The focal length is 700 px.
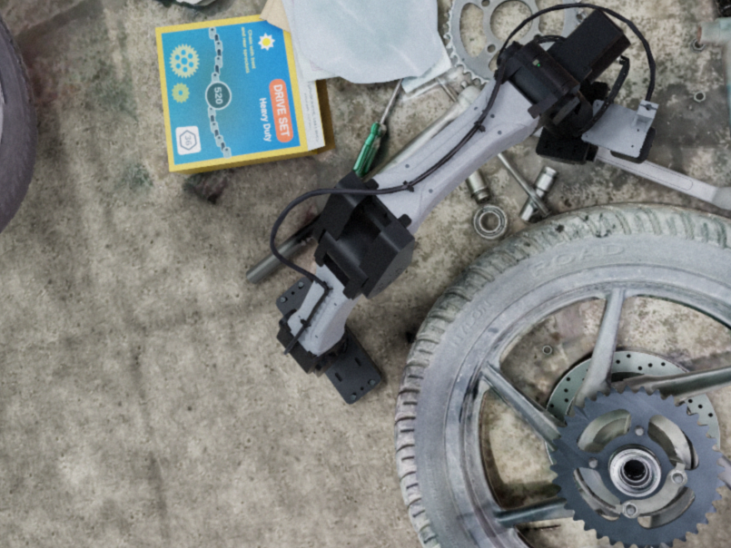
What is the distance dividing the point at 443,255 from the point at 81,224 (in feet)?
2.11

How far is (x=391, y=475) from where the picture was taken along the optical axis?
108.1 cm

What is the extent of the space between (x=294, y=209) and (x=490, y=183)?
310 millimetres

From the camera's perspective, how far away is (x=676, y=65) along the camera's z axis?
92.2 centimetres

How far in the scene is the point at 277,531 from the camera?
1147 millimetres

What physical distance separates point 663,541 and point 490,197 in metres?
0.48

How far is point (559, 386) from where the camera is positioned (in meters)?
0.98

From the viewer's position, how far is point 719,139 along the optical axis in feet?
2.99

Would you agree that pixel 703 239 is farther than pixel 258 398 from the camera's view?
No

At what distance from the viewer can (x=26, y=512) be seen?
130.6 cm

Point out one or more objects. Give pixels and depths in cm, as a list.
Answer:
- green handled screwdriver (378, 132): 103.7 cm
- blue kit box (204, 78): 109.0 cm
- black sprocket (565, 456): 84.1 cm
- silver ring spanner (723, 194): 89.2 cm

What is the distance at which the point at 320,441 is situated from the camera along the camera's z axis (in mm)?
1116

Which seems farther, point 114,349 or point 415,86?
point 114,349

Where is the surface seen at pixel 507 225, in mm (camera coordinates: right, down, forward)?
(201, -69, 990)

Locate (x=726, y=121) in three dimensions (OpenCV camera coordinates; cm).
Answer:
(47.5, -20.1, 90.7)

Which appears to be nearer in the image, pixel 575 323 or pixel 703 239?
pixel 703 239

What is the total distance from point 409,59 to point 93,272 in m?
0.66

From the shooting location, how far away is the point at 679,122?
0.93 meters
